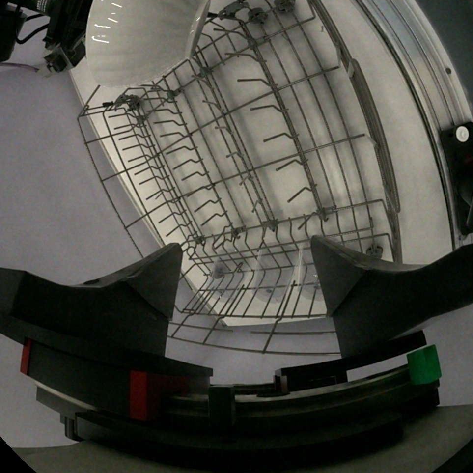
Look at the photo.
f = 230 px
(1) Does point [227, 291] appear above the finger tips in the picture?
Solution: no
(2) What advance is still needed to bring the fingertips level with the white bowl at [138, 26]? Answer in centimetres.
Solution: ~6 cm
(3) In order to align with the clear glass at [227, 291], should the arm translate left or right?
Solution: left
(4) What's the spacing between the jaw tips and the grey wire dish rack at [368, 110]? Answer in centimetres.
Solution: ~17 cm
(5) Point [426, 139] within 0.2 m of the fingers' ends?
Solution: no
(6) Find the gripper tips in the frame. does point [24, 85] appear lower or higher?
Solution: higher
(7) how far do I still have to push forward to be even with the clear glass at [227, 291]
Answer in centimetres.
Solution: ~8 cm
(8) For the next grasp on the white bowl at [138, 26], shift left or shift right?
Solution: left
